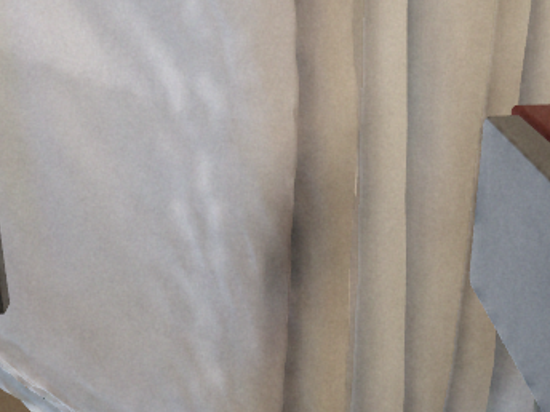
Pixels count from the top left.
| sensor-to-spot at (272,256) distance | 10.3 centimeters |
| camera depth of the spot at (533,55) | 11.3 centimeters |
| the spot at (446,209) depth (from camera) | 11.6 centimeters |
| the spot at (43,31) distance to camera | 10.7 centimeters |
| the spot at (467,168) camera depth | 11.4 centimeters |
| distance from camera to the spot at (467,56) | 10.5 centimeters |
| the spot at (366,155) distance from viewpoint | 11.1 centimeters |
